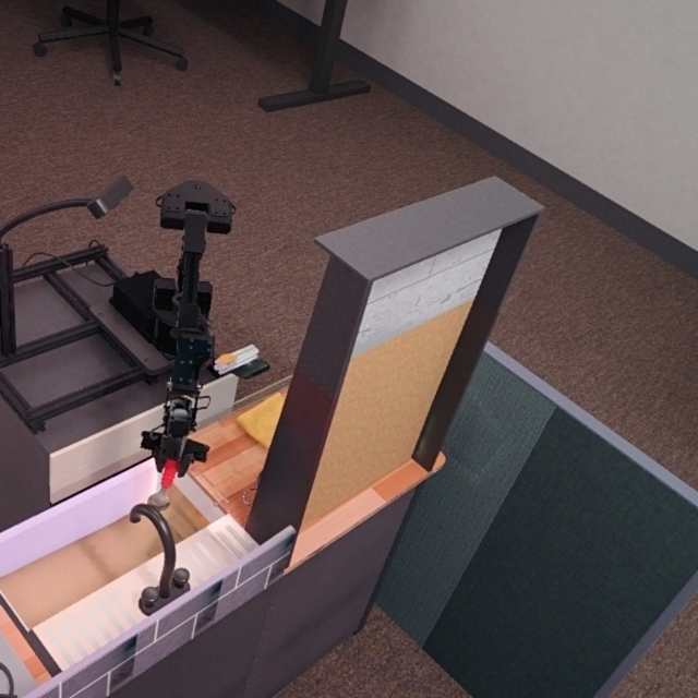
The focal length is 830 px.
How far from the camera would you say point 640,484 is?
1.296 metres

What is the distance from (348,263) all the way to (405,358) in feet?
1.020

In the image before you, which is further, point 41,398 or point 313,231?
point 313,231

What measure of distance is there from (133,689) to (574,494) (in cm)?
74.8

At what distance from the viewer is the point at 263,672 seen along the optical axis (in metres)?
1.456

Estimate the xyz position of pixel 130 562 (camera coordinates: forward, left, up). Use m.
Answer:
(1.279, 0.336, -0.328)

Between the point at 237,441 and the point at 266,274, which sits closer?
the point at 237,441

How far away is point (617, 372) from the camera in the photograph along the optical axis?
2.688 metres

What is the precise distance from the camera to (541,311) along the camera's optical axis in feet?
9.388

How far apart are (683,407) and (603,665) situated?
137.0cm

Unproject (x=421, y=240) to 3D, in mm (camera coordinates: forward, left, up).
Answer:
(962, -84, 125)

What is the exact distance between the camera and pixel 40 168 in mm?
2844

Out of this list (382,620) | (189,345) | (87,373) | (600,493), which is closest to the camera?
(189,345)

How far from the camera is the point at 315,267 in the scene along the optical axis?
108.59 inches

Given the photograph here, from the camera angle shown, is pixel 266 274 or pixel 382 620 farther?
pixel 266 274

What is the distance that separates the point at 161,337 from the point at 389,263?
2.193ft

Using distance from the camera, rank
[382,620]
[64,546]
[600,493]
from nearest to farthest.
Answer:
1. [64,546]
2. [600,493]
3. [382,620]

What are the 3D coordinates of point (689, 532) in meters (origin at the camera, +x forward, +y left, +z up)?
(1.264, -0.518, -0.279)

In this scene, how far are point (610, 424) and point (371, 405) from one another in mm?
1497

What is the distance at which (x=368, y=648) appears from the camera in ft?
5.701

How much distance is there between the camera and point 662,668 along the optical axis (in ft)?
6.114

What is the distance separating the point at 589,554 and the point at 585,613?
122mm

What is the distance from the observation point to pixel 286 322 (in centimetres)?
250.4
